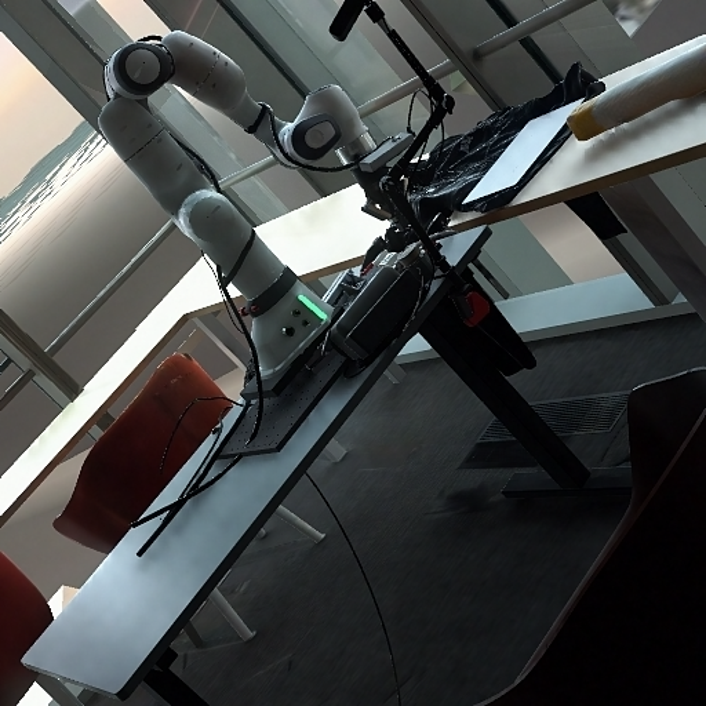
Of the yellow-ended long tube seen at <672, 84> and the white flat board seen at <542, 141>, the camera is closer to the yellow-ended long tube.
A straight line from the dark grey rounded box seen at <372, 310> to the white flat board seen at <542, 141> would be 0.6 m long.
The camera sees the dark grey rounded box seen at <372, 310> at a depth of 2.6 m.
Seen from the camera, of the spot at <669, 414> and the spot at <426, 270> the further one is the spot at <426, 270>.
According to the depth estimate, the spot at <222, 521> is 2.5 m from the camera.
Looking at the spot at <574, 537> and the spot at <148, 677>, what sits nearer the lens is the spot at <148, 677>.
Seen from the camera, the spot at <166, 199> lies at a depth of 2.7 m.
